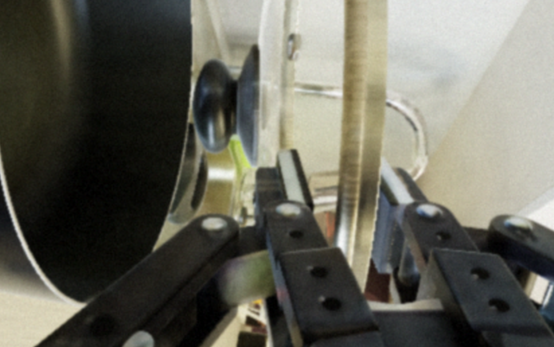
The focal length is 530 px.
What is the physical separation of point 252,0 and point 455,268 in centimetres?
86.5

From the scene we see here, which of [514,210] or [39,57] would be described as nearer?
[39,57]

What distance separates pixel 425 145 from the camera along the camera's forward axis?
0.902 meters

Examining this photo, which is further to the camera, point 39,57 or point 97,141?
point 97,141

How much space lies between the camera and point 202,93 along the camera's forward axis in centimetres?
23.5

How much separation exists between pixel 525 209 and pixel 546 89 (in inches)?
6.65

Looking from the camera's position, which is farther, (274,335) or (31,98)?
(31,98)

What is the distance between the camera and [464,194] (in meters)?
1.125

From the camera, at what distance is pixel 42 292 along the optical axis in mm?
215

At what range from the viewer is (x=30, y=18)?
350mm

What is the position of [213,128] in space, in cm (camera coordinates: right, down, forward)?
(-2.9, -2.0, 23.6)

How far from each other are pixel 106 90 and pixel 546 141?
0.599 metres

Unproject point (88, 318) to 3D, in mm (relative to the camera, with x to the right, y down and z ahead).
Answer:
(-34, 26, 91)

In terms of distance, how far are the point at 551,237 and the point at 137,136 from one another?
32.1 centimetres

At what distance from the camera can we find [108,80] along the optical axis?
400 millimetres

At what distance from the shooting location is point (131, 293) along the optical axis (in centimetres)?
9.8

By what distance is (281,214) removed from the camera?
0.128m

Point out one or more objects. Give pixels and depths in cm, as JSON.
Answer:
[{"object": "chrome sink faucet spout", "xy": [416, 174], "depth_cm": 89.8}]
